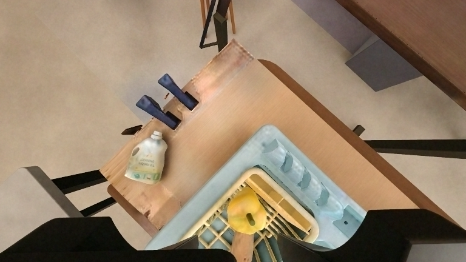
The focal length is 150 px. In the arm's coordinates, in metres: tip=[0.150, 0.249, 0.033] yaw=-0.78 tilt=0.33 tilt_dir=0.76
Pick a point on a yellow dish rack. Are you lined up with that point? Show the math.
Yellow dish rack: at (288, 205)
Spot straight below the gripper: (236, 212)
Error right in the image ~ 0.086 m
Error up in the image ~ -0.017 m (as if seen from straight overhead; perspective puts the point's pixel above the landing spot)
Image right, in the arm's axes = (cos(yaw), sin(yaw)) = (cos(-0.78), sin(-0.78)) = (0.711, -0.703)
Image up, in the arm's axes = (-sin(yaw), cos(yaw)) = (0.703, 0.711)
Move = error right * image right + error up * image up = 0.086 * (0.711, -0.703) + (-0.017) * (0.703, 0.711) = (0.049, -0.073) m
Goal = tip + move = (0.150, 0.249) + (0.049, -0.073) = (0.199, 0.176) m
Distance to move = sqrt(0.049**2 + (-0.073)**2) = 0.088 m
Lined up (within 0.02 m)? 0.088 >= 0.02, so no
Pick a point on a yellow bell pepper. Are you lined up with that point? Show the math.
Yellow bell pepper: at (249, 220)
Spot straight below the gripper: (236, 212)
Error right in the image ~ 0.014 m
Error up in the image ~ -0.003 m
Image right, in the arm's axes = (cos(yaw), sin(yaw)) = (cos(-0.78), sin(-0.78)) = (0.711, -0.703)
Image up, in the arm's axes = (-sin(yaw), cos(yaw)) = (0.703, 0.711)
Move = error right * image right + error up * image up = 0.014 * (0.711, -0.703) + (-0.003) * (0.703, 0.711) = (0.008, -0.012) m
Goal = tip + move = (0.150, 0.249) + (0.008, -0.012) = (0.158, 0.237) m
Distance to move = sqrt(0.008**2 + (-0.012)**2) = 0.014 m
Lined up (within 0.02 m)? 0.014 < 0.02, so yes
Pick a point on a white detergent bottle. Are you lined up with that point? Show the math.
White detergent bottle: at (145, 160)
Spot straight below the gripper: (236, 212)
Error right in the image ~ -0.160 m
Error up in the image ~ 0.058 m
Image right, in the arm's axes = (cos(yaw), sin(yaw)) = (cos(-0.78), sin(-0.78)) = (0.711, -0.703)
Image up, in the arm's axes = (-sin(yaw), cos(yaw)) = (0.703, 0.711)
Move = error right * image right + error up * image up = -0.160 * (0.711, -0.703) + 0.058 * (0.703, 0.711) = (-0.073, 0.154) m
Goal = tip + move = (0.150, 0.249) + (-0.073, 0.154) = (0.077, 0.403) m
Distance to move = sqrt((-0.073)**2 + 0.154**2) = 0.170 m
Lined up (within 0.02 m)? 0.170 >= 0.02, so no
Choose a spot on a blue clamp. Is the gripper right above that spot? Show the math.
Blue clamp: at (150, 104)
Spot straight below the gripper: (236, 212)
Error right in the image ~ -0.143 m
Error up in the image ~ 0.157 m
Image right, in the arm's axes = (cos(yaw), sin(yaw)) = (cos(-0.78), sin(-0.78)) = (0.711, -0.703)
Image up, in the arm's axes = (-sin(yaw), cos(yaw)) = (0.703, 0.711)
Move = error right * image right + error up * image up = -0.143 * (0.711, -0.703) + 0.157 * (0.703, 0.711) = (0.009, 0.212) m
Goal = tip + move = (0.150, 0.249) + (0.009, 0.212) = (0.159, 0.461) m
Distance to move = sqrt(0.009**2 + 0.212**2) = 0.212 m
Lined up (within 0.02 m)? 0.212 >= 0.02, so no
